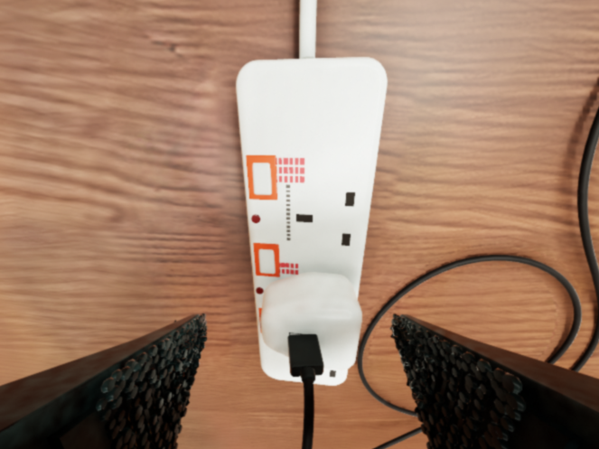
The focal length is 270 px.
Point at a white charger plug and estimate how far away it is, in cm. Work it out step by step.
Pixel: (339, 327)
Endpoints: (261, 310), (361, 325)
Apparent size = √((361 − 261)² + (325 − 310)²) = 101 px
Real size ≈ 4.9 cm
Distance = focal length × real size / apparent size = 270 × 4.9 / 101 = 13.1 cm
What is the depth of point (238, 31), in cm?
12.5
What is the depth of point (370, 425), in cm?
28.0
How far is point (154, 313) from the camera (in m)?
0.205
